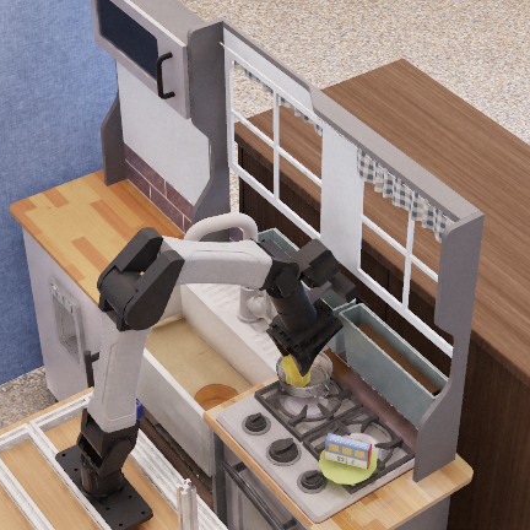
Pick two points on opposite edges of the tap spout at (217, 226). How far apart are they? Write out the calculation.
True size ≈ 11.3 cm
Endpoints: (192, 226), (256, 226)
Size in the image = 256 - 192 = 64 px
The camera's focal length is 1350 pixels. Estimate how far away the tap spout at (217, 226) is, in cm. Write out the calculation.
Depth = focal length * true size / size in the image = 1350 * 11.3 / 64 = 238.4 cm
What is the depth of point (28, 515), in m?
2.100
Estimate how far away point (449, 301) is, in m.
1.994
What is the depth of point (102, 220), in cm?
269.9
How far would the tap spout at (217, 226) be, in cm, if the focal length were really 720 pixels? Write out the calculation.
Depth = focal length * true size / size in the image = 720 * 11.3 / 64 = 127.1 cm
